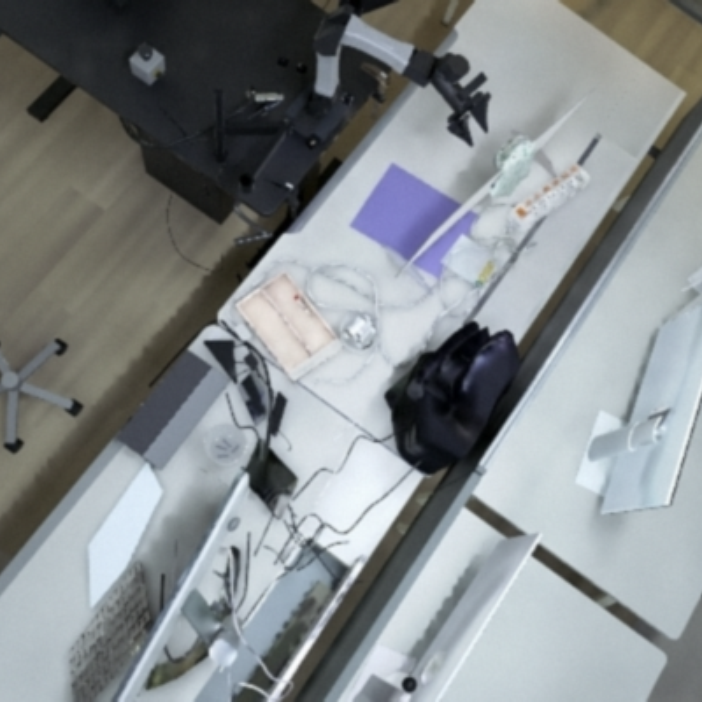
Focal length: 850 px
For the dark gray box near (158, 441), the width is 15 cm.
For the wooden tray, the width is 18 cm.
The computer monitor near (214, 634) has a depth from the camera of 192 cm.
